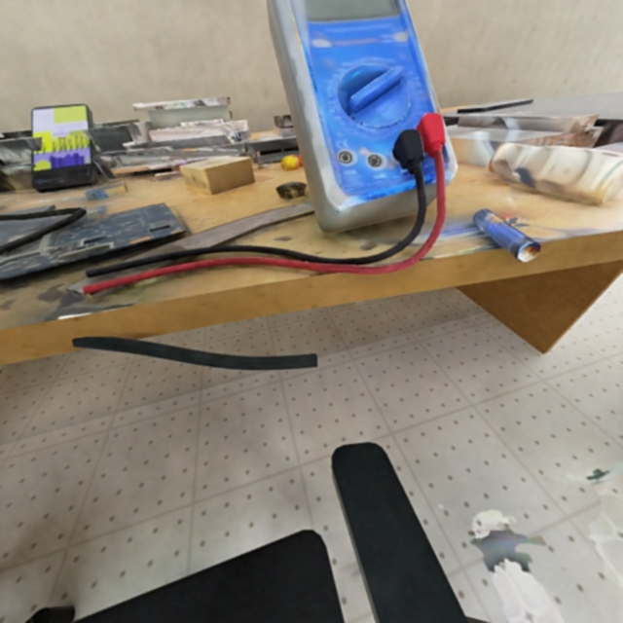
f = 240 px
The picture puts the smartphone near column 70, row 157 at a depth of 0.354 m.
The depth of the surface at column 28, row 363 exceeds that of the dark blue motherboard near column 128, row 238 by 0.932 m.
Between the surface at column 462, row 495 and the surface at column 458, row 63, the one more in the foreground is the surface at column 462, row 495.
